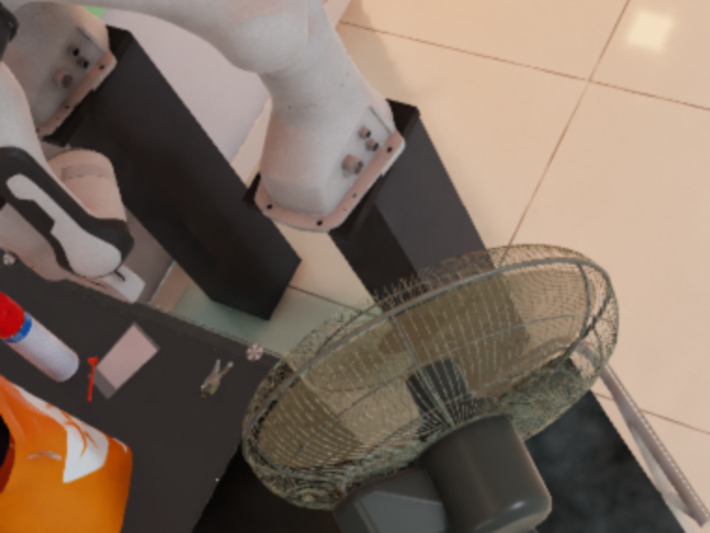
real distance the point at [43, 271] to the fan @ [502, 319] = 0.65 metres
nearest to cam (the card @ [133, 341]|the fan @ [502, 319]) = the fan
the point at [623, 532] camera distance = 1.80 metres
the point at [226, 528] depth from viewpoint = 1.95 metres
